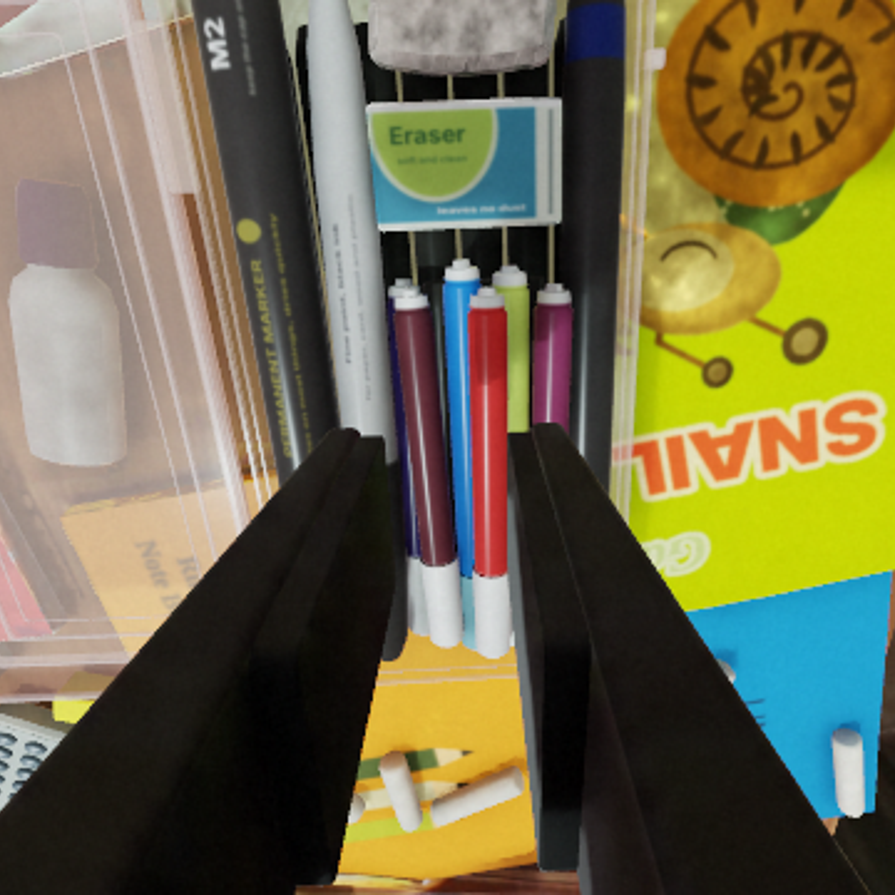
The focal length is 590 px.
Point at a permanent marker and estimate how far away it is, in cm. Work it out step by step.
Location: (262, 165)
Edge pixels: (233, 243), (312, 230)
Size in pixels = √((312 − 233)² + (243 − 230)²) = 80 px
Physical size ≈ 1.5 cm
Distance = focal length × physical size ÷ size in pixels = 590 × 1.5 ÷ 80 = 11.1 cm
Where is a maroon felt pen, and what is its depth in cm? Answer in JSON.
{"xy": [433, 510], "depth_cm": 13.1}
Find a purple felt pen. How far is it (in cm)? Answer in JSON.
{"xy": [555, 403], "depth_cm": 12.3}
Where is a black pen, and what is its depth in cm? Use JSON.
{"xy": [597, 336], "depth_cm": 12.1}
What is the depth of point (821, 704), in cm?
20.1
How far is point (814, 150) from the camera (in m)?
0.13
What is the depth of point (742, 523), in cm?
16.3
